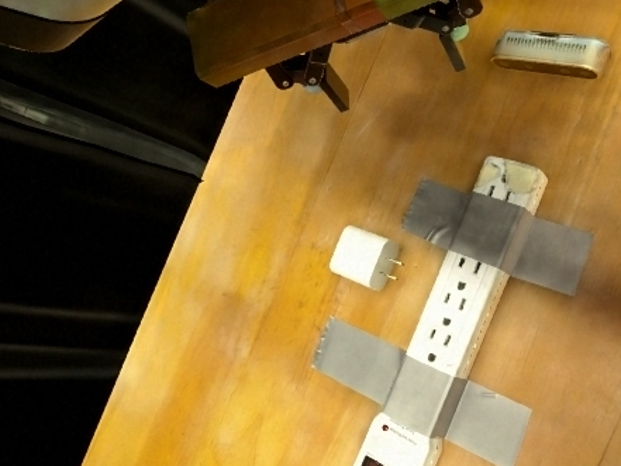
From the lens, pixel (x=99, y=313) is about 694 mm away.
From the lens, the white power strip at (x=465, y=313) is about 492 mm away.
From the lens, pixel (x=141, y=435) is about 678 mm away.
